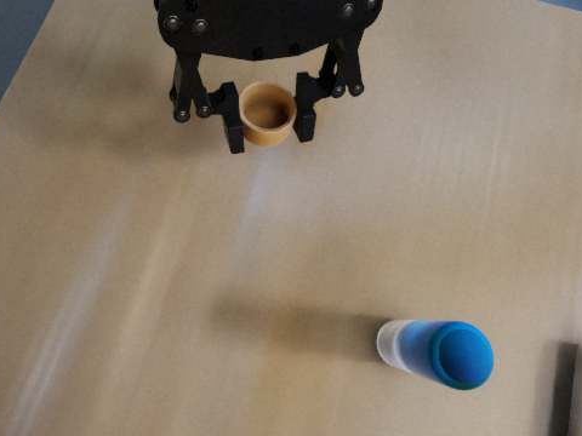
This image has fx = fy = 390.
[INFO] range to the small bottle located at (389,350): 0.204 m.
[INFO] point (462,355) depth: 0.152 m.
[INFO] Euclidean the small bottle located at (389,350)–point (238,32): 0.167 m.
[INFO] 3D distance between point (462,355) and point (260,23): 0.150 m.
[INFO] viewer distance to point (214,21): 0.146 m.
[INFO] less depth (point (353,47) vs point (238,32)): Point (238,32).
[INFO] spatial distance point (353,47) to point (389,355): 0.153 m.
